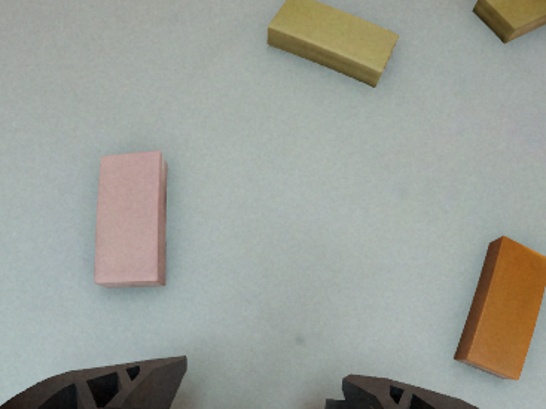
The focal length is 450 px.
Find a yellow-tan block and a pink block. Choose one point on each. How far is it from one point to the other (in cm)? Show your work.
Yellow-tan block: at (342, 33), depth: about 19.1 cm
Pink block: at (142, 204), depth: about 17.5 cm
Offset in the image plane: about 12.2 cm
Depth offset = 19.1 - 17.5 = 1.6 cm
Distance = sqrt(offset in the image plane^2 + depth offset^2) = sqrt(12.2^2 + 1.6^2) = 12.3 cm
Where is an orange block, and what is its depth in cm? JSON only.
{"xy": [494, 313], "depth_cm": 16.7}
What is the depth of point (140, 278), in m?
0.169
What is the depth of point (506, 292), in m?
0.168
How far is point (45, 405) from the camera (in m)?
0.075
